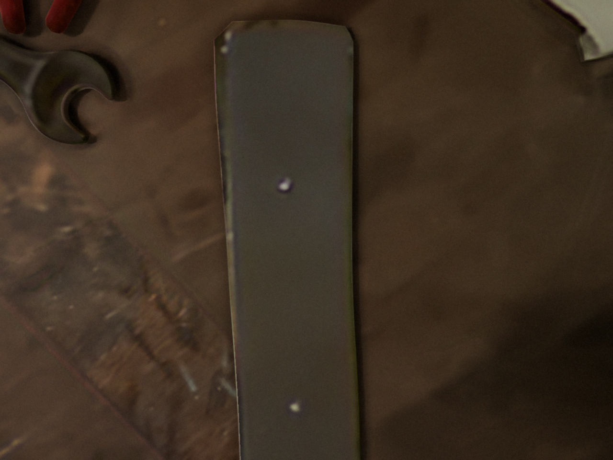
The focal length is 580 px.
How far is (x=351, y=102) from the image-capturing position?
0.221m

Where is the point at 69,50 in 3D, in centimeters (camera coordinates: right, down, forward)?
(-8.9, -6.8, 21.8)

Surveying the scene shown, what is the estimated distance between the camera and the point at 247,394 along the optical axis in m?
0.226

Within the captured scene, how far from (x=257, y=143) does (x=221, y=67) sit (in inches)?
1.26

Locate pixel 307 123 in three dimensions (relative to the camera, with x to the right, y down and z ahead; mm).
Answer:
(0, -41, 222)

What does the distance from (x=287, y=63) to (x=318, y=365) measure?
117 millimetres

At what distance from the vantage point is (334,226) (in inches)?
8.79

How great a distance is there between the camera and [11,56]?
21.8 cm

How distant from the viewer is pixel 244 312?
225 millimetres

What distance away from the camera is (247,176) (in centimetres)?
22.3

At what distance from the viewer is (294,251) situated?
0.734 feet

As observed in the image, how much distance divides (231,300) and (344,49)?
0.105 m

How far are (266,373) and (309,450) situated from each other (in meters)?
0.035

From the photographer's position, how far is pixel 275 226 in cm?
22.3

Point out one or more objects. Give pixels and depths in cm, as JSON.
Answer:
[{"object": "dark double wrench", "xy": [43, 100], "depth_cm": 21.9}, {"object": "grey flat bar", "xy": [272, 190], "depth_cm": 22.3}, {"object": "red handled pliers", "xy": [53, 22], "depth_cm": 21.4}]
